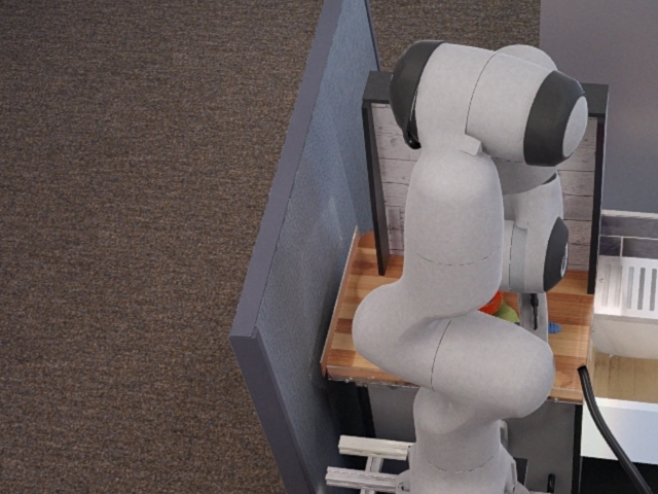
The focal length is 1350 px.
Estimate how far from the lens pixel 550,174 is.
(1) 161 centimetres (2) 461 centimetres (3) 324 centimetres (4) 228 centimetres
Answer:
(1) 161 centimetres
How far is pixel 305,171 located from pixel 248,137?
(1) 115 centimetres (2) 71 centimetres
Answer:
(1) 115 centimetres
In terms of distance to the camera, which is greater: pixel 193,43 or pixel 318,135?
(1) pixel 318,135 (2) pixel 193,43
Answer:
(2) pixel 193,43
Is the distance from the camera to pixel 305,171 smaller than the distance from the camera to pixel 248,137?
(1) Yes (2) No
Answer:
(1) Yes
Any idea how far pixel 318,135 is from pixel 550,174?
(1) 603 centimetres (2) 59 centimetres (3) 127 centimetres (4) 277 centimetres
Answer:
(2) 59 centimetres
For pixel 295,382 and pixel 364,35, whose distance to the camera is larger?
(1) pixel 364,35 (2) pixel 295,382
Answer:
(1) pixel 364,35
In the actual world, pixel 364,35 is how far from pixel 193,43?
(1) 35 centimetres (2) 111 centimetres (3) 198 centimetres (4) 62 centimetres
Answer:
(2) 111 centimetres
